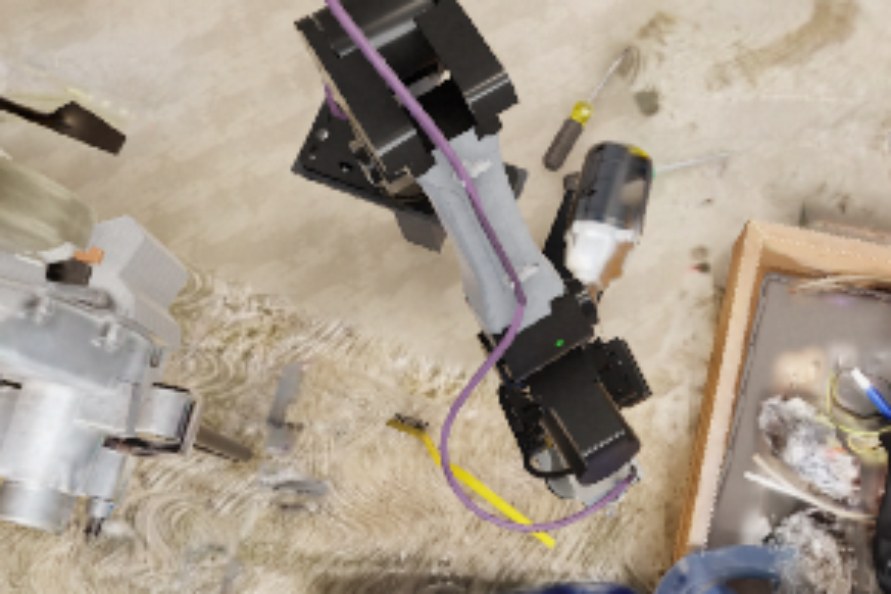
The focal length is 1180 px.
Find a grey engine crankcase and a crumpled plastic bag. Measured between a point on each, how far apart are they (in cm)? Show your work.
Grey engine crankcase: pixel (38, 310), depth ≈ 93.0 cm
Crumpled plastic bag: pixel (809, 451), depth ≈ 116.7 cm
Gap across the image ≈ 67.3 cm
Depth gap = 116.7 - 93.0 = 23.7 cm
Total distance = √(gap across the image² + depth gap²) = √(67.3² + 23.7²) = 71.4 cm
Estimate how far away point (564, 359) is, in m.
0.895
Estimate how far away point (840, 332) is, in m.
1.251
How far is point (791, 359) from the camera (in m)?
1.243
